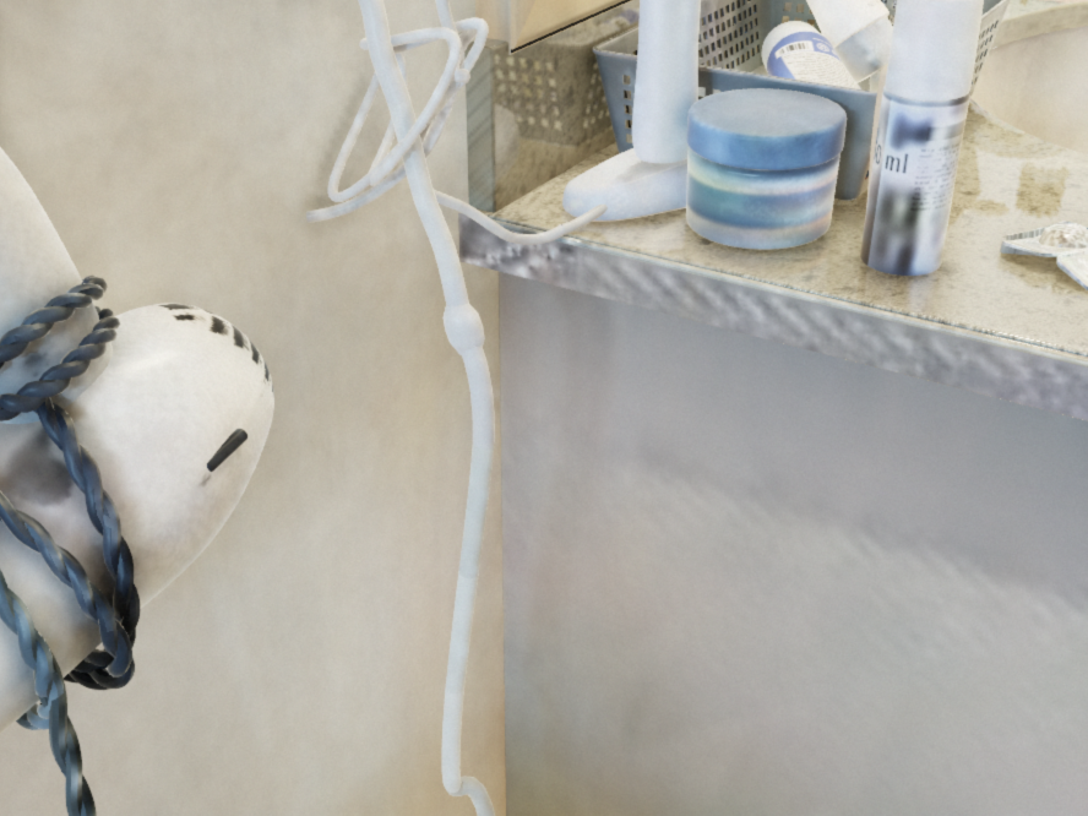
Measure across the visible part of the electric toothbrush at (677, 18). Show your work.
True span ~ 2.7 cm
Opposite edges: (639, 17), (699, 20)
Apparent span = sqrt((699 - 639)**2 + (20 - 17)**2) = 60 px
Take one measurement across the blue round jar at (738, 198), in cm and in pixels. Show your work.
True span ~ 6.6 cm
Opposite edges: (686, 196), (833, 202)
Apparent span = sqrt((833 - 686)**2 + (202 - 196)**2) = 147 px
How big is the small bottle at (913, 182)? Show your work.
True span ~ 7.7 cm
Opposite edges: (900, 275), (925, 100)
Apparent span = sqrt((925 - 900)**2 + (275 - 100)**2) = 177 px
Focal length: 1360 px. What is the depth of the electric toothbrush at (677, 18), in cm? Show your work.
Depth = focal length * true span / apparent span = 1360 * 2.7 / 60 = 61.2 cm
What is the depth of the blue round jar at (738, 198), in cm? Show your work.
Depth = focal length * true span / apparent span = 1360 * 6.6 / 147 = 61.1 cm
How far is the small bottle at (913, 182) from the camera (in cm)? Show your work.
Depth = focal length * true span / apparent span = 1360 * 7.7 / 177 = 59.2 cm
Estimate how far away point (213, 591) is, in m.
0.583
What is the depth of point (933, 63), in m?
0.544
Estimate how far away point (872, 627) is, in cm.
67.1
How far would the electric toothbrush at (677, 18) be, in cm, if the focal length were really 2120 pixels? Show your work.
Depth = focal length * true span / apparent span = 2120 * 2.7 / 60 = 95.4 cm
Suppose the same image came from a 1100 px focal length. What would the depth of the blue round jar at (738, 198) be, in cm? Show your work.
Depth = focal length * true span / apparent span = 1100 * 6.6 / 147 = 49.4 cm
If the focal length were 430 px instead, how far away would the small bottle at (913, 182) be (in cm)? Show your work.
Depth = focal length * true span / apparent span = 430 * 7.7 / 177 = 18.7 cm
